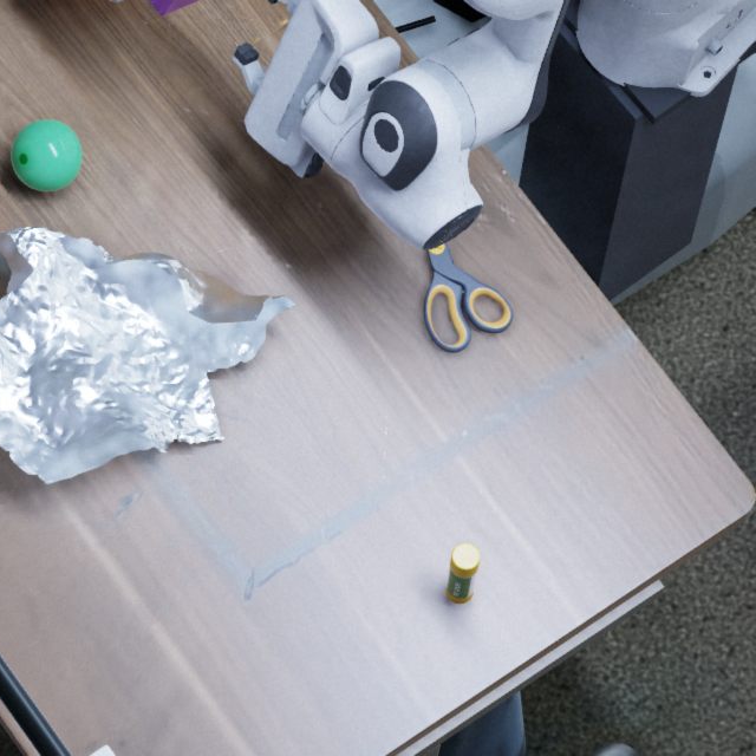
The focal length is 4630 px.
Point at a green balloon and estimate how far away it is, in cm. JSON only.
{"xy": [57, 149], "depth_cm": 452.4}
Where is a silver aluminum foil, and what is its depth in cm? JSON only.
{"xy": [103, 352], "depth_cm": 449.3}
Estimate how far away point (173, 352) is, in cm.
451.5
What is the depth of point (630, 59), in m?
4.576
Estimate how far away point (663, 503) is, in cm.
446.0
